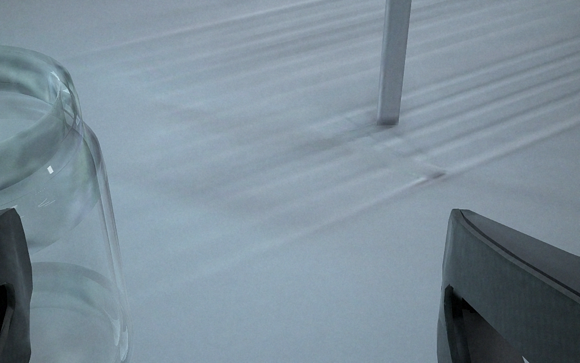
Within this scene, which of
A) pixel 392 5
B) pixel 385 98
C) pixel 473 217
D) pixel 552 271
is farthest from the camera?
pixel 385 98

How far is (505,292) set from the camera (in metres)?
0.072

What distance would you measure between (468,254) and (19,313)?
0.063 m

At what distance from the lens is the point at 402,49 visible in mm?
361

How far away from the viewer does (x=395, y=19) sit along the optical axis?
351mm

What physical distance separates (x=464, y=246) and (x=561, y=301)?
0.029 metres

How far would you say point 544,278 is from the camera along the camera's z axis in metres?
0.064

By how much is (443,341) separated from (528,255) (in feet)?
0.085

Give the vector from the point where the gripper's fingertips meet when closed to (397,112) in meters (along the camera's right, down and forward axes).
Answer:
(0.069, -0.049, 0.280)

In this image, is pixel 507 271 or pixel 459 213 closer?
pixel 507 271

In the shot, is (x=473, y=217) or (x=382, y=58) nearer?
(x=473, y=217)

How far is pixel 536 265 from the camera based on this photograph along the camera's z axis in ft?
0.229

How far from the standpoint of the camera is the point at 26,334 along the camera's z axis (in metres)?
0.100

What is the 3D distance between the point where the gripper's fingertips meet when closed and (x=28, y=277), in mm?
32

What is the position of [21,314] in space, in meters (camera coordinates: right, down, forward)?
(-0.039, 0.019, 0.099)

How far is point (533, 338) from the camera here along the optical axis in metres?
0.065

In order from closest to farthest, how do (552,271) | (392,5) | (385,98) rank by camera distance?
(552,271), (392,5), (385,98)

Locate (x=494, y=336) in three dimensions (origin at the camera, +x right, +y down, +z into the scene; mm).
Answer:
(28, 21, 92)

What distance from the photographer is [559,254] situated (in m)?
0.075

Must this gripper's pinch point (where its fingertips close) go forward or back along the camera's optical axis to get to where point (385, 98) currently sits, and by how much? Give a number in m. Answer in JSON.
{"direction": "forward", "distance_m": 0.274}

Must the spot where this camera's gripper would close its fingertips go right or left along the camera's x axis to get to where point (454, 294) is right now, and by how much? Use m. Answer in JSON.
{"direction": "right", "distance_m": 0.033}

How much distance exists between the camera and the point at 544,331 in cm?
6.3

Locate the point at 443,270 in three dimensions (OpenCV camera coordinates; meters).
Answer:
(0.024, 0.014, 0.106)
